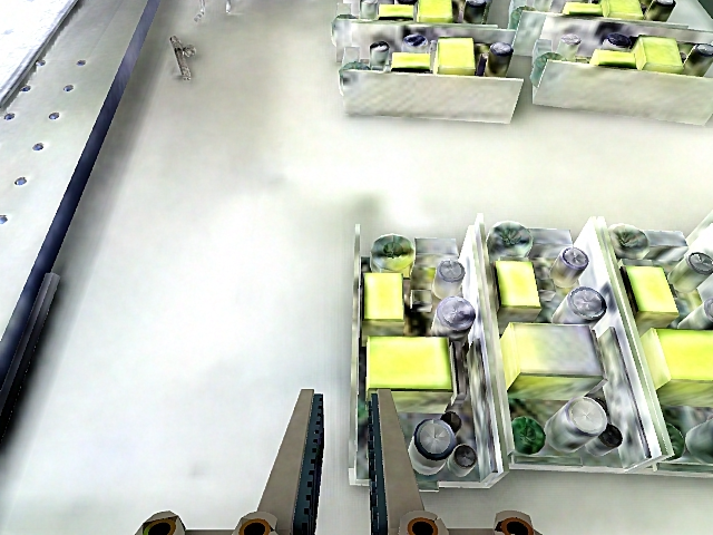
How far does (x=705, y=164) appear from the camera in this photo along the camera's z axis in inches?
10.59

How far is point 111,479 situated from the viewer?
0.179 meters

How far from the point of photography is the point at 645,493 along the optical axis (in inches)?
6.91

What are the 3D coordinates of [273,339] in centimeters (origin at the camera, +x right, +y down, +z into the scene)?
(-3.6, 3.1, 21.0)

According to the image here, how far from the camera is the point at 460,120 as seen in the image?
0.951 feet

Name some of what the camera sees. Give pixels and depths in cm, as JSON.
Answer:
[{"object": "dark rod", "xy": [51, 282], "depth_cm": 22.0}]

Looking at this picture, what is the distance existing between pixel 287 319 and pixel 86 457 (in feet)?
0.304

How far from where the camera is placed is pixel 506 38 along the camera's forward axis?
29.6 centimetres

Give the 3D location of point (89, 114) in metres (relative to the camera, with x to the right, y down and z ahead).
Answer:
(-0.152, -0.087, 0.276)

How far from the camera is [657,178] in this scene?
0.862 ft

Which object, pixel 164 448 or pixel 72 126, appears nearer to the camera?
pixel 164 448

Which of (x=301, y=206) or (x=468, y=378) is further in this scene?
(x=301, y=206)

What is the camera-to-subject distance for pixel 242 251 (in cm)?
23.7

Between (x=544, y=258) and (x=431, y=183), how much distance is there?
2.82 inches

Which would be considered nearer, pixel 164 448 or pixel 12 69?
pixel 164 448

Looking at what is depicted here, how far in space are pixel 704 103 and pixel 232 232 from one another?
273mm

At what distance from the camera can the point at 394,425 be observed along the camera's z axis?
5.36 inches

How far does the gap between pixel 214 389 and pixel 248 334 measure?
0.027 m
